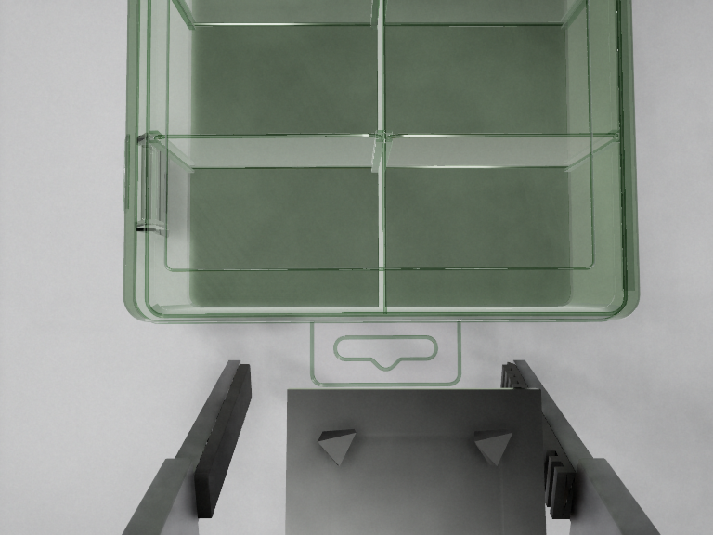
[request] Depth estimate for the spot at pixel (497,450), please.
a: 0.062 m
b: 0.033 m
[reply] a
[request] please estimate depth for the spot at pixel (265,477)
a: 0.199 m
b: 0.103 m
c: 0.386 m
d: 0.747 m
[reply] a
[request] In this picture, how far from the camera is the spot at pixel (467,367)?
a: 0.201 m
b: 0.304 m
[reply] a
